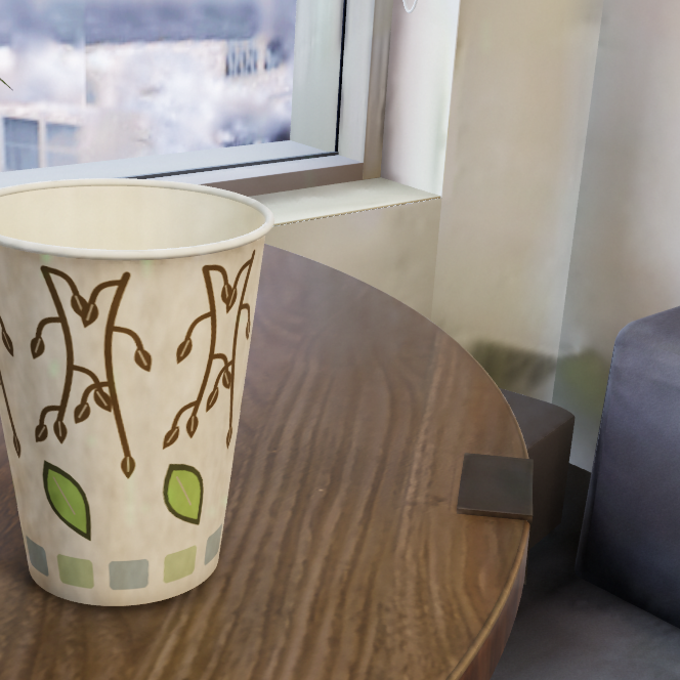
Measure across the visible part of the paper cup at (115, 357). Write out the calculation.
True size ≈ 13.3 cm
Endpoints: (115, 178), (115, 606)
Size in the image = 606 - 178 = 428 px
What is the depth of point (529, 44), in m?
1.851
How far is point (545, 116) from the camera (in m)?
1.929
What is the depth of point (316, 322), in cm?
64.2
